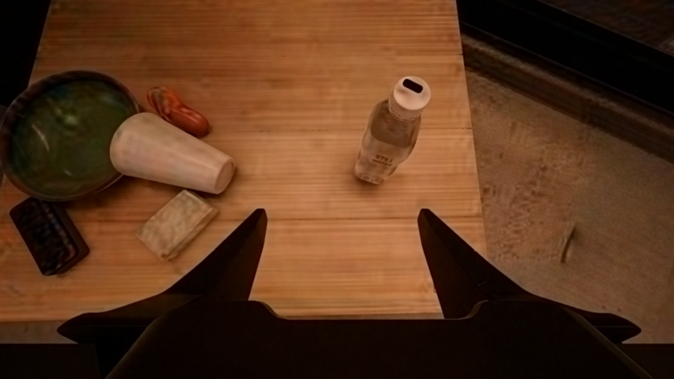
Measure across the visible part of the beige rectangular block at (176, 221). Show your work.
Actual size ≈ 6.5 cm
Edge pixels: (162, 207), (193, 238)
Apparent size = sqrt((193 - 162)^2 + (238 - 207)^2) = 44 px
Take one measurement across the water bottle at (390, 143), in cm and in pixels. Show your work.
Actual size ≈ 5.4 cm
Edge pixels: (363, 134), (411, 150)
Apparent size = sqrt((411 - 363)^2 + (150 - 134)^2) = 51 px
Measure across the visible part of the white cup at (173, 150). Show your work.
Actual size ≈ 8.2 cm
Edge pixels: (166, 183), (178, 128)
Apparent size = sqrt((178 - 166)^2 + (183 - 128)^2) = 56 px
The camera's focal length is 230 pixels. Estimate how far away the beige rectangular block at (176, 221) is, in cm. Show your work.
Distance = focal length * actual size / apparent size = 230 * 6.5 / 44 = 34.0 cm
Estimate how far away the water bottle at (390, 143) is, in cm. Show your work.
Distance = focal length * actual size / apparent size = 230 * 5.4 / 51 = 24.4 cm
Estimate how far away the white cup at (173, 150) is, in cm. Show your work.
Distance = focal length * actual size / apparent size = 230 * 8.2 / 56 = 33.7 cm
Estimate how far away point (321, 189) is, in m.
0.390
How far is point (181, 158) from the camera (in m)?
0.321
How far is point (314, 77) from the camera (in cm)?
43.0
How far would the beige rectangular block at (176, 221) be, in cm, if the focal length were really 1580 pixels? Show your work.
Distance = focal length * actual size / apparent size = 1580 * 6.5 / 44 = 233.4 cm
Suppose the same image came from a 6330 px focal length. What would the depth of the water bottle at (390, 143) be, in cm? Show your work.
Distance = focal length * actual size / apparent size = 6330 * 5.4 / 51 = 670.2 cm
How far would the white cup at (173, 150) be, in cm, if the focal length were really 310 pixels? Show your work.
Distance = focal length * actual size / apparent size = 310 * 8.2 / 56 = 45.4 cm
